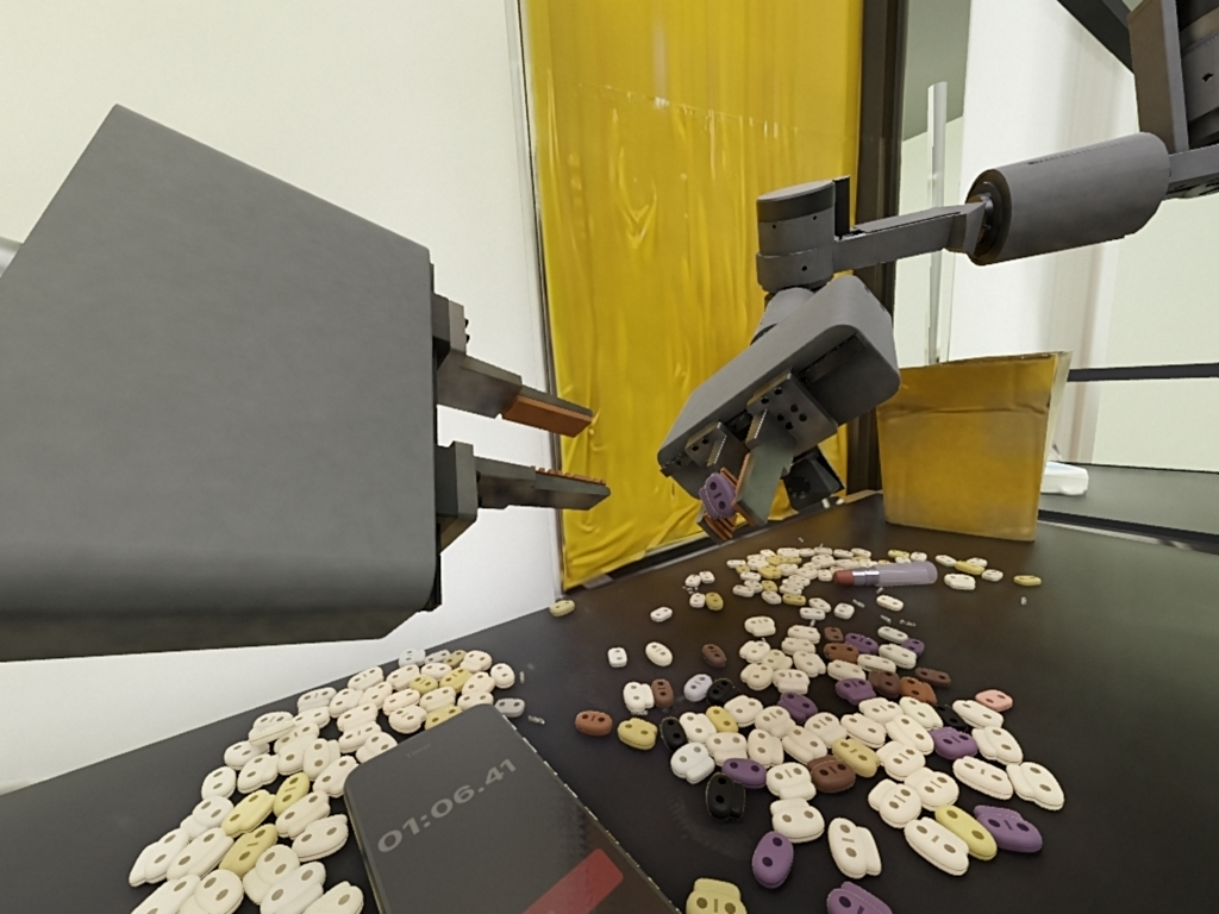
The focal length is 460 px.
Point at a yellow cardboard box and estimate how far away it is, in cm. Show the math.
Position in the image: (954, 415)
Edges: (955, 531), (977, 357)
Apparent span = √((977 − 955)² + (531 − 357)²) = 175 px
Actual span ≈ 19.1 cm
Depth = focal length × actual span ÷ apparent span = 460 × 19.1 ÷ 175 = 50.2 cm
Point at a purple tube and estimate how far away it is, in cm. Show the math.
Position in the image: (864, 576)
Edges: (833, 577), (936, 571)
Apparent span = √((936 − 833)² + (577 − 571)²) = 103 px
Actual span ≈ 8.0 cm
Depth = focal length × actual span ÷ apparent span = 460 × 8.0 ÷ 103 = 35.7 cm
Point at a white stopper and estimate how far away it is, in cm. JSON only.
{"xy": [917, 739], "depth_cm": 22.2}
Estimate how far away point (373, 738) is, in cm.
24.2
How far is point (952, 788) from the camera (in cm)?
19.5
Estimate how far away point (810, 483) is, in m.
0.25
